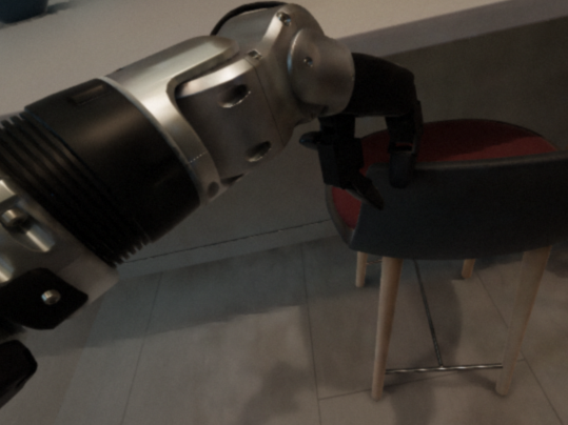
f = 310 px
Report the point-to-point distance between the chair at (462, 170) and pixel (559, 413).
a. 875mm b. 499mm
a
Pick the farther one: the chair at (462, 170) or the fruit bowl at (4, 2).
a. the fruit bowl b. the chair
a
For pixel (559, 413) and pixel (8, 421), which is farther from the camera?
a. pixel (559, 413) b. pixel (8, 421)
b
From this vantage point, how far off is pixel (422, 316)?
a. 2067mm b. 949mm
b
